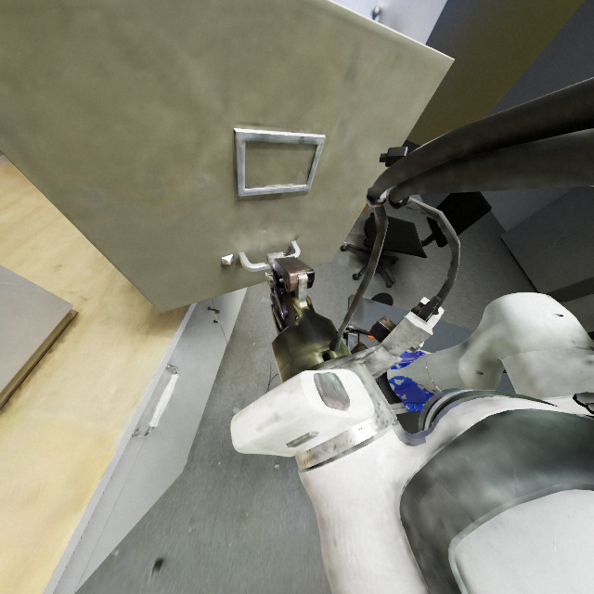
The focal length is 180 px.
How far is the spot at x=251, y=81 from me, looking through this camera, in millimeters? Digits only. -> 122
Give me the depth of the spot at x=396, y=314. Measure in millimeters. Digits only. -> 781
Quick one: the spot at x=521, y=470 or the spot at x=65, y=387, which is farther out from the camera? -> spot at x=65, y=387
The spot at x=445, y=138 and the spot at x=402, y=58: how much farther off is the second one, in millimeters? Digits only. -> 125
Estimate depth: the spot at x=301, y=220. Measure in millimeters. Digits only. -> 260
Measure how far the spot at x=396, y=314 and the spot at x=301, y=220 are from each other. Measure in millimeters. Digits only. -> 698
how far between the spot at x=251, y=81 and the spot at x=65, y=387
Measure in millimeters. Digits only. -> 512
